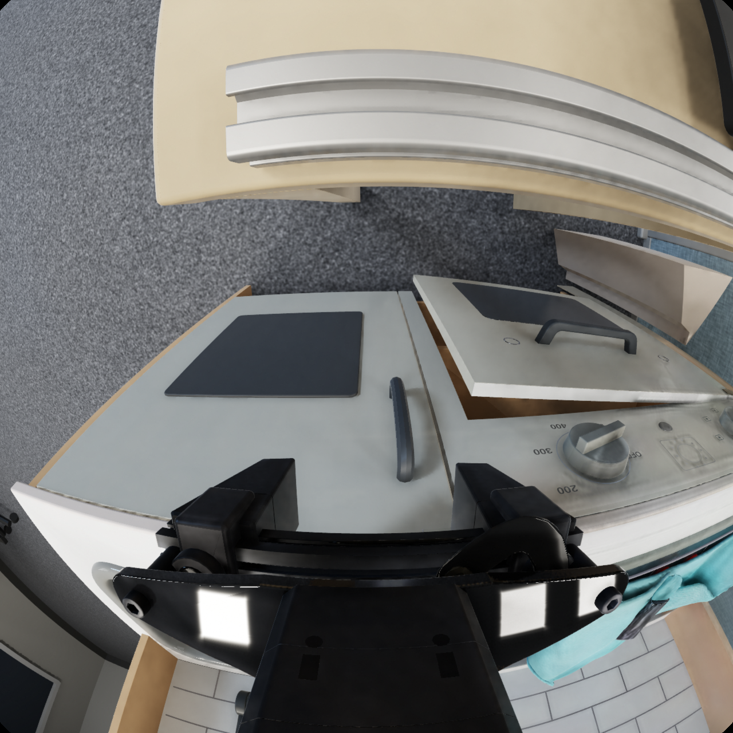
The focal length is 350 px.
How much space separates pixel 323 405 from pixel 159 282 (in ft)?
1.848

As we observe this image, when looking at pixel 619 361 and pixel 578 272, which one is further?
pixel 578 272

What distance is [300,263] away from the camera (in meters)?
0.596

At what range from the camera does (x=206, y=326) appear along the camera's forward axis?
0.404m

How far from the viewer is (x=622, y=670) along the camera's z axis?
0.211 meters

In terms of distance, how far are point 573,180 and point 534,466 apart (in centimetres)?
15.6

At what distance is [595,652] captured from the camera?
0.170m

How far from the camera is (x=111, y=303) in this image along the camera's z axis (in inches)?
24.50

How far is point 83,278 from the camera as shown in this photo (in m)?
0.593

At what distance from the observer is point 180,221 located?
0.555m

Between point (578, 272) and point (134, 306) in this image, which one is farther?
point (134, 306)

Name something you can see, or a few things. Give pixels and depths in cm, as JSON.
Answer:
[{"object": "oven door", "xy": [496, 355], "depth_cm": 24.8}, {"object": "stove knob", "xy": [600, 453], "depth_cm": 16.5}]

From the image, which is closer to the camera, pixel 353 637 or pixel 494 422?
pixel 353 637

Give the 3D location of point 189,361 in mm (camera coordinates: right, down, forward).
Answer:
(-172, -5, 314)

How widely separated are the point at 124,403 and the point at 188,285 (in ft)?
1.440

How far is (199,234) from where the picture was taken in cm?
56.8

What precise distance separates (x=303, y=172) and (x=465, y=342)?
219 millimetres

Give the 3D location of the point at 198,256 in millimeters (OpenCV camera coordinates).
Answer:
(-314, -206, 586)
